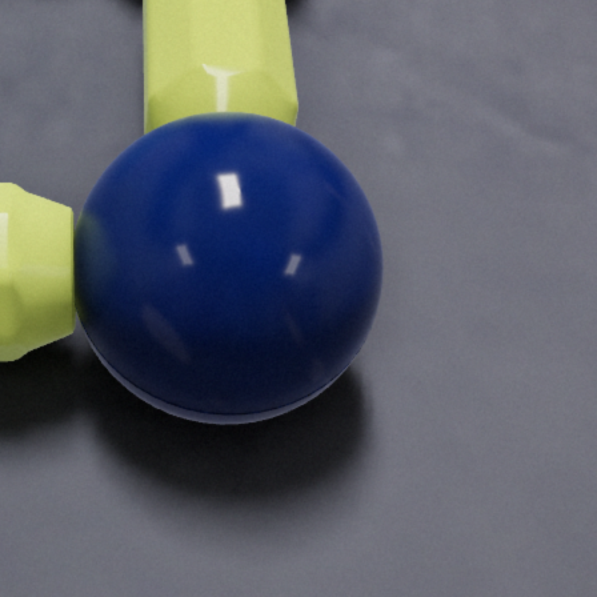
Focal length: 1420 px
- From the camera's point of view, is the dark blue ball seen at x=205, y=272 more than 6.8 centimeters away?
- yes
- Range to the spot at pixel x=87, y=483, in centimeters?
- about 15.6 centimeters
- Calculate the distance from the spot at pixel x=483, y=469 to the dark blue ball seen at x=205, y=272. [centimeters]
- about 4.8 centimeters
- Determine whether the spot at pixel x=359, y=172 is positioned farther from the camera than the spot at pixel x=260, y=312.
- yes
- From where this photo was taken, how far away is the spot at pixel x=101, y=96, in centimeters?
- about 19.8 centimeters
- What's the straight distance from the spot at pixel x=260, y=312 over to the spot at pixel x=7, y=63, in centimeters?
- about 7.6 centimeters
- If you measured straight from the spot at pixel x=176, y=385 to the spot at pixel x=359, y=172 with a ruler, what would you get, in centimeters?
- about 6.2 centimeters
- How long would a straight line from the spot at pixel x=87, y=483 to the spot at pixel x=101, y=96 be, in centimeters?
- about 6.4 centimeters
